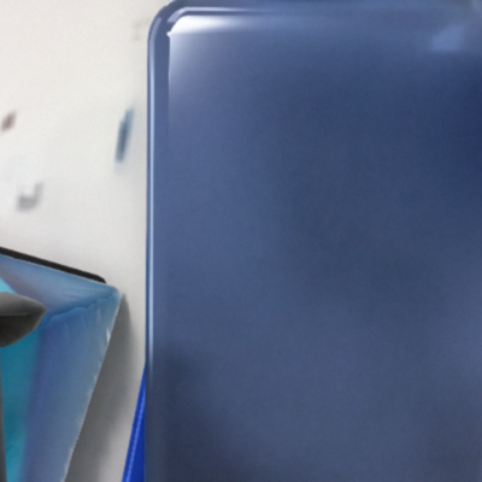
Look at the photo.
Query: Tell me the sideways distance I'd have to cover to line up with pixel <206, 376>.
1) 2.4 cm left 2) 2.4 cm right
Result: 1)
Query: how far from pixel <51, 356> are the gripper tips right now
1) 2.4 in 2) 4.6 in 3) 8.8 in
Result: 1)
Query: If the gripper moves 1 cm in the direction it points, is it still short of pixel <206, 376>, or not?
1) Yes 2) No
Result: 1)
